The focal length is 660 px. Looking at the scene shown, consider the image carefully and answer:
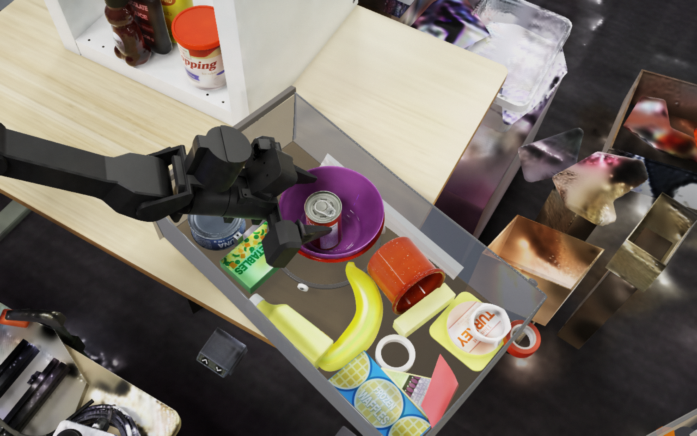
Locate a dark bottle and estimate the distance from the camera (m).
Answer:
(133,36), 1.094 m

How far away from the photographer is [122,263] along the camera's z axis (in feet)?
6.381

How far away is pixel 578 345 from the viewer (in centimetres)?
184.8

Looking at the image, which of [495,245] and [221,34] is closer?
[221,34]

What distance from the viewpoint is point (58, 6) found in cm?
111.9

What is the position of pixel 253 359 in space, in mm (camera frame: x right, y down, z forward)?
(-261, 390, 1809)

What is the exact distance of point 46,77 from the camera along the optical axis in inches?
46.53

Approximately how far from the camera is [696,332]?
1.909 metres

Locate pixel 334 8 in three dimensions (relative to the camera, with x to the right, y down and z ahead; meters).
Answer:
(-0.026, -0.387, 1.221)

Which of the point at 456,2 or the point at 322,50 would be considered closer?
the point at 322,50

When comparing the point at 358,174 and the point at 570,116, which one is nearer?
the point at 358,174

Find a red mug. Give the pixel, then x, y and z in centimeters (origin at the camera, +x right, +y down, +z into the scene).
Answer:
[396, 276], at (6.7, 8.1, 91.5)

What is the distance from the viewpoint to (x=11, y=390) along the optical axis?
3.074 ft

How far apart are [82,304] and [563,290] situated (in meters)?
1.303

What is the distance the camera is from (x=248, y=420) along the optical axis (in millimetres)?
1723

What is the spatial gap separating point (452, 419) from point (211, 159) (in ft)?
4.035

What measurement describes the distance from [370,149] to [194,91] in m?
0.318

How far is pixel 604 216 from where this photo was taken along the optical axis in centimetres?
139.1

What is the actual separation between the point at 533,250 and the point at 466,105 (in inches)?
21.90

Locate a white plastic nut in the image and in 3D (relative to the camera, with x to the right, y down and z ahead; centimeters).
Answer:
[500,313], at (21.9, 13.8, 94.7)
